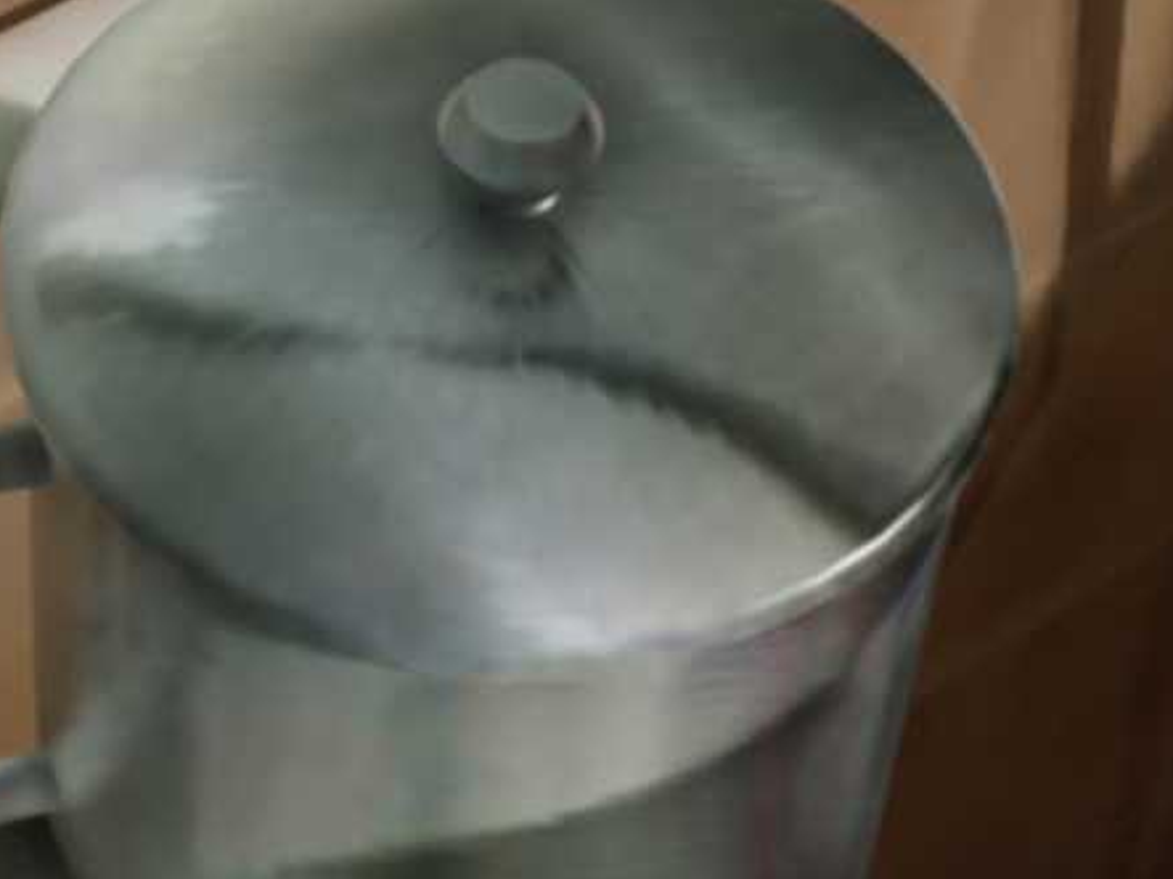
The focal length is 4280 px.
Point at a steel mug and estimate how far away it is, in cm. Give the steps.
Pixel: (599, 356)
Edge pixels: (0, 210), (897, 743)
Span in pixels = sqrt((897 - 0)^2 + (743 - 210)^2) = 1043 px
Actual span ≈ 13.2 cm
Depth = focal length * actual span / span in pixels = 4280 * 13.2 / 1043 = 54.2 cm
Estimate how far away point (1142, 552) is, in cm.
109.6
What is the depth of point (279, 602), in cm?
49.3
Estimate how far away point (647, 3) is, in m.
0.54
